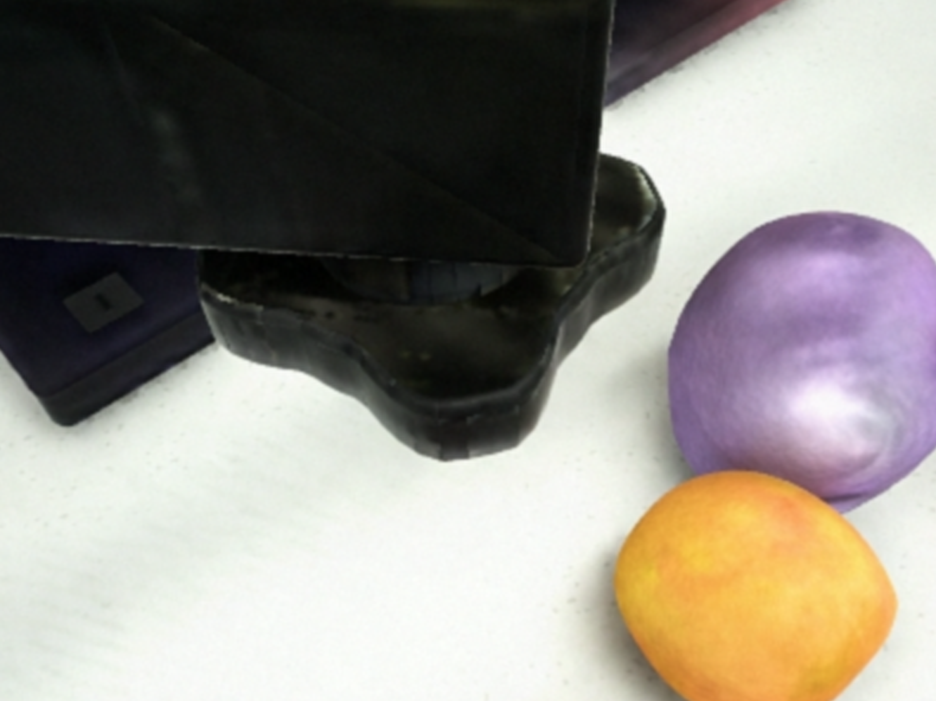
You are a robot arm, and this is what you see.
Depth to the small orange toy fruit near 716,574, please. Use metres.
0.171
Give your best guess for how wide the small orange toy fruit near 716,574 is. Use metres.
0.052
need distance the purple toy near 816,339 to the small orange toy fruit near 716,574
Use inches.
2.1
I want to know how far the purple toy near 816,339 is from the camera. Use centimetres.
17.9
